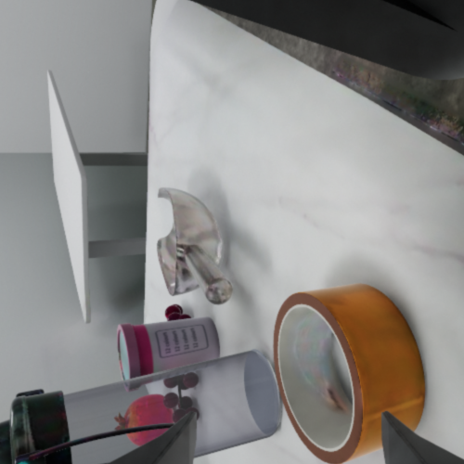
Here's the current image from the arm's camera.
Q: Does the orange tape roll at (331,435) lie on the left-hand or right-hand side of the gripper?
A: Right, I think.
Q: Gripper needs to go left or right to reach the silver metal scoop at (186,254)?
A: Should be left.
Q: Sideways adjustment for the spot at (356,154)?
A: For the spot at (356,154): 4 cm right.
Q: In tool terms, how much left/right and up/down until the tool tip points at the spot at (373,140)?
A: Jog 5 cm right and 14 cm up.
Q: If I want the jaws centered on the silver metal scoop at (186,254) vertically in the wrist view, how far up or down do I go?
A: Approximately 7 cm up.
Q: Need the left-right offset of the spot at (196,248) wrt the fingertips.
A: Should be 8 cm left.
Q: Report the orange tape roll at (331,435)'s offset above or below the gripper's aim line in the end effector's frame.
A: Around 4 cm down, I think.
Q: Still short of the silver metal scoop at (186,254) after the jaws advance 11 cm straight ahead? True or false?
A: true
